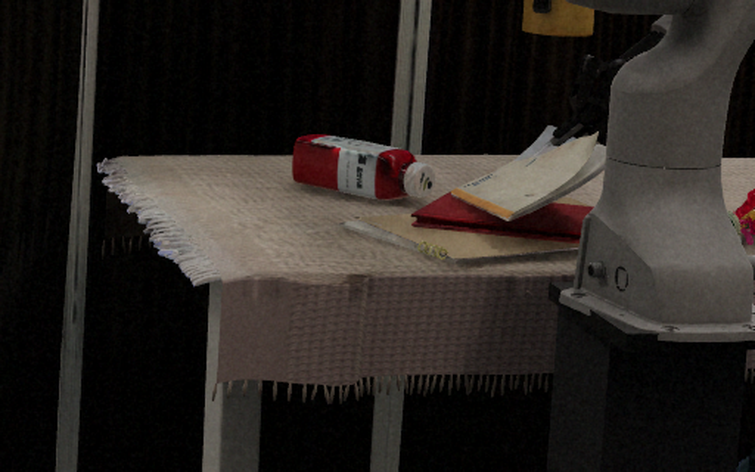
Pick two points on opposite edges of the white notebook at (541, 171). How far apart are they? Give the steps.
Actual size ~ 15.0 cm
Opposite edges: (484, 210), (598, 133)
Size in the image = sqrt((598 - 484)**2 + (210 - 133)**2) = 138 px
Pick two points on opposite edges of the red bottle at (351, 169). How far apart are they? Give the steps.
Actual size ~ 6.6 cm
Opposite edges: (347, 193), (358, 140)
Size in the image = sqrt((358 - 347)**2 + (193 - 140)**2) = 54 px
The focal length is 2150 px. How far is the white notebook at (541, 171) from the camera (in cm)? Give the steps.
Depth = focal length * actual size / size in the image = 2150 * 15.0 / 138 = 233.7 cm
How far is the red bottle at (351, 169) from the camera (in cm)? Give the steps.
Depth = focal length * actual size / size in the image = 2150 * 6.6 / 54 = 262.8 cm
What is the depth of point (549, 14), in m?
2.68
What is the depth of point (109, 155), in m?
3.08
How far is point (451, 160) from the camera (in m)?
2.88
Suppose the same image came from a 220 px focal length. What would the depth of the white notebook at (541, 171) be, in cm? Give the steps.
Depth = focal length * actual size / size in the image = 220 * 15.0 / 138 = 23.9 cm
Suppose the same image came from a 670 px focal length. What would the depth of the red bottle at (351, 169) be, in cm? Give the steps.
Depth = focal length * actual size / size in the image = 670 * 6.6 / 54 = 81.9 cm
